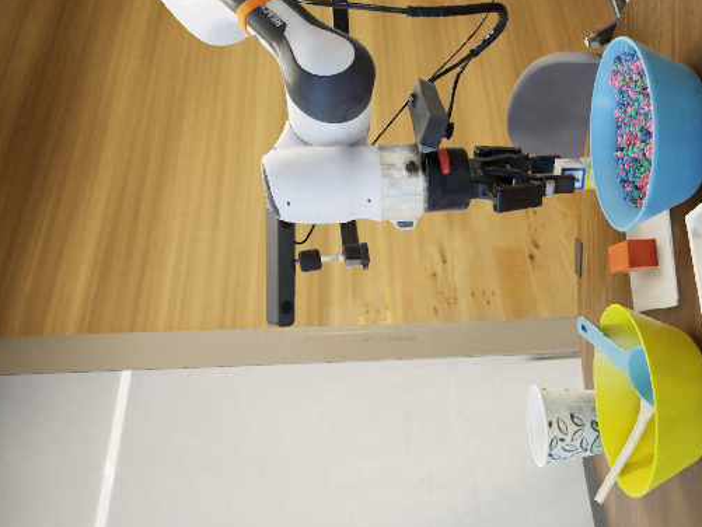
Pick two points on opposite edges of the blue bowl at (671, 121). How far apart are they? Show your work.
Real size ≈ 14.4 cm
Edge pixels: (650, 49), (650, 218)
Size in the image = 218 − 49 = 169 px
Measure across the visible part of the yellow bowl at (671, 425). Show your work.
Real size ≈ 13.8 cm
Edge pixels: (650, 318), (669, 477)
Size in the image = √((669 − 650)² + (477 − 318)²) = 160 px
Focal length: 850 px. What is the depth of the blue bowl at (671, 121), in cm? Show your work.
Depth = focal length × real size ÷ size in the image = 850 × 14.4 ÷ 169 = 72.4 cm
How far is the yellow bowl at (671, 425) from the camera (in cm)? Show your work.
Depth = focal length × real size ÷ size in the image = 850 × 13.8 ÷ 160 = 73.3 cm
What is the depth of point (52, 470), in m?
2.196
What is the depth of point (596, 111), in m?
0.845
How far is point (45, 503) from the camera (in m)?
2.140
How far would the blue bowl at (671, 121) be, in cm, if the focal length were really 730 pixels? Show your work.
Depth = focal length × real size ÷ size in the image = 730 × 14.4 ÷ 169 = 62.2 cm
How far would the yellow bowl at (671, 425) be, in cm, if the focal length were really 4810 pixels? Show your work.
Depth = focal length × real size ÷ size in the image = 4810 × 13.8 ÷ 160 = 414.9 cm
